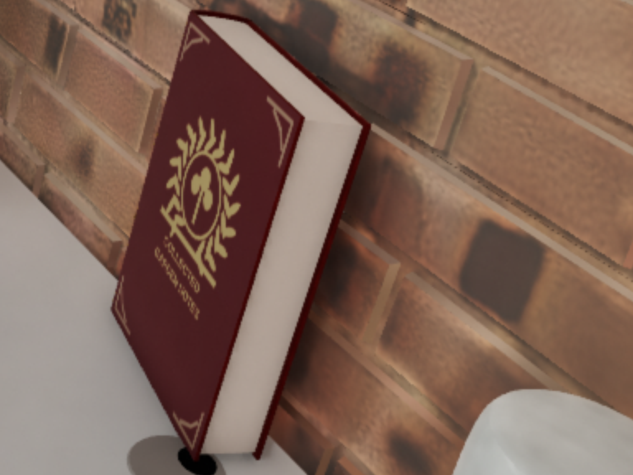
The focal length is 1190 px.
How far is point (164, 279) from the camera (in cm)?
71.5
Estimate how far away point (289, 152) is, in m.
0.591
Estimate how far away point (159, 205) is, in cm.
73.1
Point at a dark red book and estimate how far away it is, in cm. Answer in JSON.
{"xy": [253, 127], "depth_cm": 62.8}
